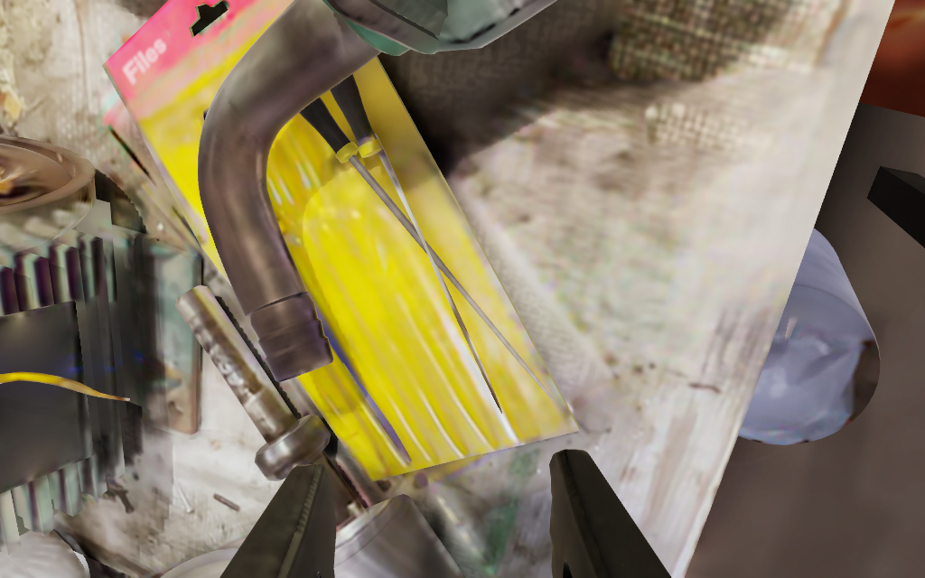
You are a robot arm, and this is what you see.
> Does the thin needle file at <331, 134> appear on the right-hand side relative to the gripper? Write 1 for yes and 0 for no.
0
> What's the remaining forward stroke to the green pump housing at <283, 326>?
~8.9 centimetres.
> distance left right from fingers to point <258, 123>?
Left by 5.2 centimetres.
> Estimate the straight-line distance from the gripper tips to point <6, 548>.
~22.2 centimetres.
> Along the approach direction, how far must the gripper still advance to reach the thin needle file at <331, 134>?
~14.9 centimetres.
> how much further does the gripper need to advance to be level with point <258, 123>
~12.1 centimetres.
> left or right of the gripper, the green pump housing at <283, 326>?
Left.
